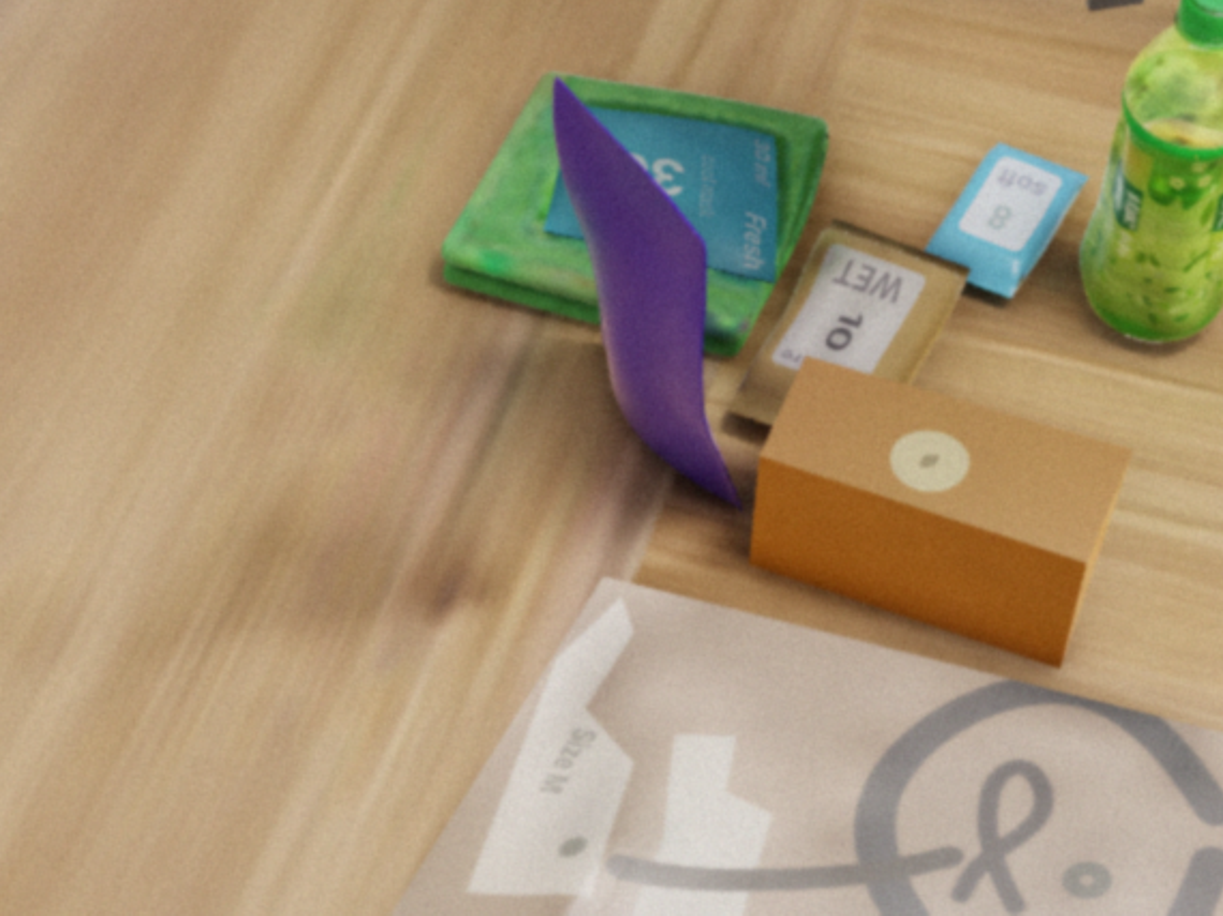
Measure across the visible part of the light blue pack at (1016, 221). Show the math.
Real span ~ 4.9 cm
Edge pixels: (965, 188), (1049, 243)
Apparent span = sqrt((1049 - 965)**2 + (243 - 188)**2) = 100 px
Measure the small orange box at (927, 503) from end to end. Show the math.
Real span ~ 14.9 cm
Edge pixels: (762, 448), (1096, 559)
Apparent span = sqrt((1096 - 762)**2 + (559 - 448)**2) = 352 px
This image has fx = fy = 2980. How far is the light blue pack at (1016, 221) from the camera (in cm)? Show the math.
Distance = focal length * real span / apparent span = 2980 * 4.9 / 100 = 146.0 cm
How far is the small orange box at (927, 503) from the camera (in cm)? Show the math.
Distance = focal length * real span / apparent span = 2980 * 14.9 / 352 = 126.1 cm
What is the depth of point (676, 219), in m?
1.206
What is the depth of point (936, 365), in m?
1.402
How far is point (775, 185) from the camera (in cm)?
143.2
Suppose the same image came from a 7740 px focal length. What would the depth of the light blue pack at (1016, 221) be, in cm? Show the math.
Distance = focal length * real span / apparent span = 7740 * 4.9 / 100 = 379.3 cm
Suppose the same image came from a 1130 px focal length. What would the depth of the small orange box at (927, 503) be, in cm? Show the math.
Distance = focal length * real span / apparent span = 1130 * 14.9 / 352 = 47.8 cm
